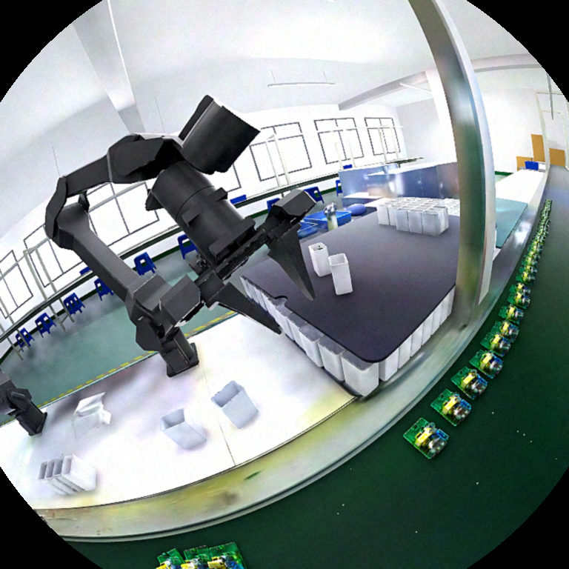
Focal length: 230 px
Q: How far back from the lens is the circuit board at pixel (467, 379), in millimetres?
A: 194 mm
Q: what is distance of the empty case at pixel (430, 224) to the camera
[millimetres]
A: 408 mm
Q: Which is further into the scene, the white cloth at pixel (94, 412) or the metal rail at pixel (394, 399)?
A: the white cloth
Q: Estimate how far from the lens point (211, 224) is. [millimetres]
A: 200 mm
Q: Between point (67, 428) and point (416, 205), which is nearer the lens?
A: point (67, 428)
